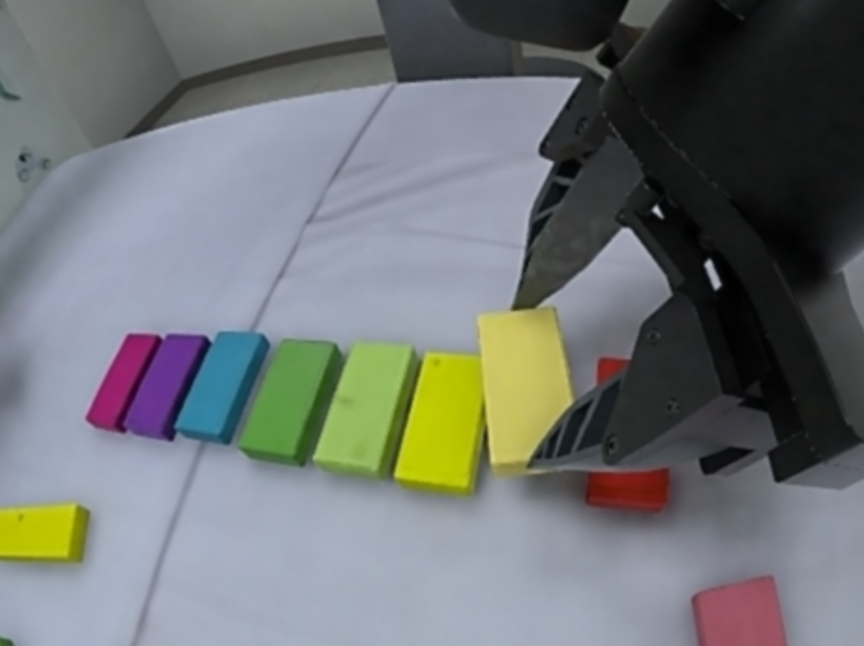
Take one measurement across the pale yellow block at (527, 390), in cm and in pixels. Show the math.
Real size ≈ 2.9 cm
Edges: (483, 395), (571, 387)
Size in the image = sqrt((571 - 483)^2 + (395 - 387)^2) = 88 px
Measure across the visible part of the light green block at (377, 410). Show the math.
Real size ≈ 3.2 cm
Edges: (333, 398), (402, 417)
Size in the image = sqrt((402 - 333)^2 + (417 - 398)^2) = 72 px
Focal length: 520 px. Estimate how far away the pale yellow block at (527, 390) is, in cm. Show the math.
Distance = focal length * real size / size in the image = 520 * 2.9 / 88 = 17.1 cm
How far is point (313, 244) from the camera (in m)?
0.297
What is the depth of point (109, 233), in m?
0.364
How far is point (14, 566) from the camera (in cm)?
21.6
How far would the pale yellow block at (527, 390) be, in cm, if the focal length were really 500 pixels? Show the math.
Distance = focal length * real size / size in the image = 500 * 2.9 / 88 = 16.5 cm
